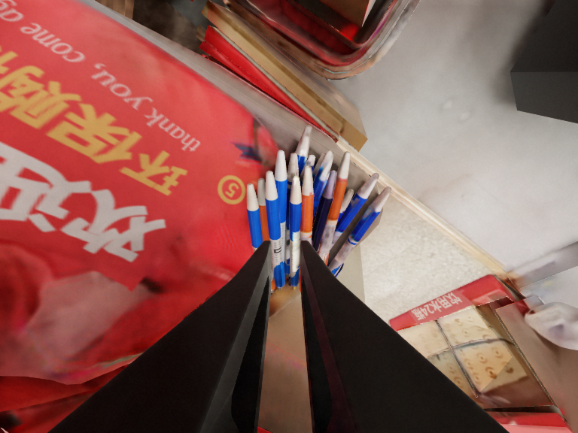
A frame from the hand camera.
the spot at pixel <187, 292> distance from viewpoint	13.3 centimetres
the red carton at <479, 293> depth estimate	78.2 centimetres
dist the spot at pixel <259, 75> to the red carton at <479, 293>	99.6 centimetres
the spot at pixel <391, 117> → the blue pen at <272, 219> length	56.9 centimetres
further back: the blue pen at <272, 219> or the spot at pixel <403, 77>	the spot at pixel <403, 77>
